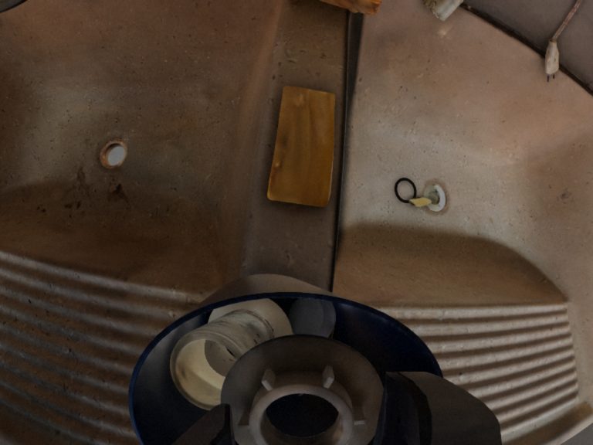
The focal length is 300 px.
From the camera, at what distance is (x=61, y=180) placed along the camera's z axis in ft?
1.454

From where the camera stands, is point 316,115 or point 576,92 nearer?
point 316,115

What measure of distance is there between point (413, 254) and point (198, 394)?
1.591 feet

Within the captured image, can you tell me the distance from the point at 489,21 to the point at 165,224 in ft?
1.912

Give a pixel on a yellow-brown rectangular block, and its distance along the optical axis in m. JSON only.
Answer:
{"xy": [304, 116], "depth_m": 0.224}

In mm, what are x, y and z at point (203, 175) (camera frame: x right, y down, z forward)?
(-152, -76, 468)

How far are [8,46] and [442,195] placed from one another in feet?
2.975

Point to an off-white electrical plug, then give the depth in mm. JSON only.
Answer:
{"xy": [554, 53], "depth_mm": 272}

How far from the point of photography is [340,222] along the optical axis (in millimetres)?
473

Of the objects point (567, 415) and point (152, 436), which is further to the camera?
point (567, 415)

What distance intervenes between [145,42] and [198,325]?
0.433m

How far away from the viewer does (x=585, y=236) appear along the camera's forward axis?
386mm

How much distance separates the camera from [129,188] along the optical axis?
1.527 feet

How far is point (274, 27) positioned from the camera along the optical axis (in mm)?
277

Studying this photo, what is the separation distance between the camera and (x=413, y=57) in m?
0.375

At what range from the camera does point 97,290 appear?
0.918ft

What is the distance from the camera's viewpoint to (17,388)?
0.193 metres

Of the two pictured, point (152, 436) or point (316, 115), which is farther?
point (316, 115)

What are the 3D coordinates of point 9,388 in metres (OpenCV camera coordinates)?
(-0.334, 0.194, 0.191)
